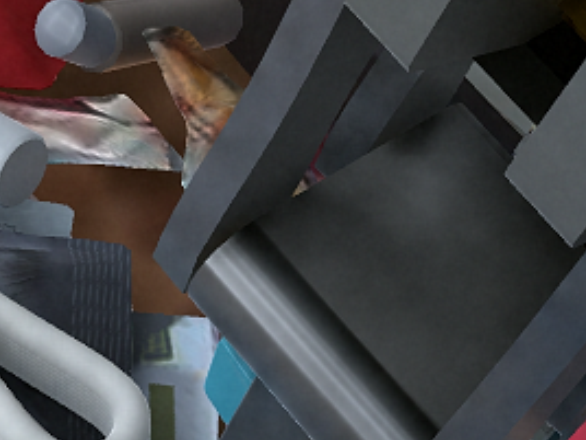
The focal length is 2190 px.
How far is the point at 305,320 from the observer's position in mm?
178

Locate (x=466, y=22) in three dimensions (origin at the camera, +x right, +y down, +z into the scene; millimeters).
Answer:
(12, -14, 153)

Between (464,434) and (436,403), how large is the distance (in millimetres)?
10

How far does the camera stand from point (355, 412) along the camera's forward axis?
0.176 metres

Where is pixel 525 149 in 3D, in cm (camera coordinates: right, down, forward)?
(1.6, -0.5, 14.7)

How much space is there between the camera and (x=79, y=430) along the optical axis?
34.1cm

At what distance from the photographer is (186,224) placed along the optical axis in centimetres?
18.0

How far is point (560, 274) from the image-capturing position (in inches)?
7.47

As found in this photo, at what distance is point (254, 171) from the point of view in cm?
17.3

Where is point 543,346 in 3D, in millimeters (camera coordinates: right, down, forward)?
(18, 9, 158)

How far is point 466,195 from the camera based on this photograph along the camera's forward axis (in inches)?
7.53

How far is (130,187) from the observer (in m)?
0.452

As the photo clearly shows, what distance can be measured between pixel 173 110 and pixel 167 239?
0.291 metres

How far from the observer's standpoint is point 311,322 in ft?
0.585

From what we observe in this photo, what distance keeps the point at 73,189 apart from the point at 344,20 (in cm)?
29.6
